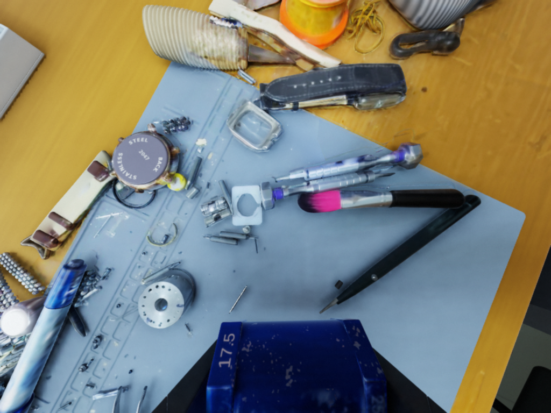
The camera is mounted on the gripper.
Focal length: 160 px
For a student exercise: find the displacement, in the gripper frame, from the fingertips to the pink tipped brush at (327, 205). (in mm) 35 right; 78 up; 39 forward
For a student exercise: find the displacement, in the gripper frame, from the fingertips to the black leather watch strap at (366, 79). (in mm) 64 right; 175 up; 49 forward
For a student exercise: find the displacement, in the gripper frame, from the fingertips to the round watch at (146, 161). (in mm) 100 left; 110 up; 35 forward
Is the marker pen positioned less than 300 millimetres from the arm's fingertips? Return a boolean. True
